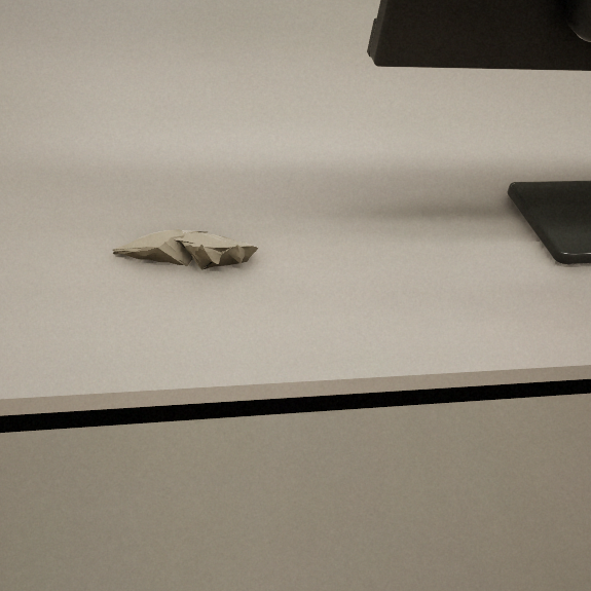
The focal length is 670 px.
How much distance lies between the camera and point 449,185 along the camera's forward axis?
0.44m

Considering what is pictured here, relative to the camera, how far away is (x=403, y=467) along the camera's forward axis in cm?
25.9

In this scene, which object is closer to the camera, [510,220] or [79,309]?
[79,309]

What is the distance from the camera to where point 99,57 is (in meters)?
0.56

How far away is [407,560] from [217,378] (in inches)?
4.26

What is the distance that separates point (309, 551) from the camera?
228 millimetres

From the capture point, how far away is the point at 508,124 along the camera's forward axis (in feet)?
1.74

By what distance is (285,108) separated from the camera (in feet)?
1.68

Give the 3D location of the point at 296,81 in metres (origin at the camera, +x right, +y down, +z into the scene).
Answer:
(0.001, -0.178, 0.556)

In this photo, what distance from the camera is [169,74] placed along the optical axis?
54.1 centimetres

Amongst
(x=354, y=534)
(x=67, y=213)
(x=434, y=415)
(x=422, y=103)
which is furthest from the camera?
(x=422, y=103)

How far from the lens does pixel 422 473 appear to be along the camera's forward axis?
258 millimetres

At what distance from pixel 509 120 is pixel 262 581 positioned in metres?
0.43

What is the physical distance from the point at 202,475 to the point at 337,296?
0.416 feet

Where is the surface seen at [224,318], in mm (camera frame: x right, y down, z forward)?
(-34, 11, 319)

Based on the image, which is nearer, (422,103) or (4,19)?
(422,103)

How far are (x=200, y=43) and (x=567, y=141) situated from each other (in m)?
0.33

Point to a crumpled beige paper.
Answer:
(162, 251)
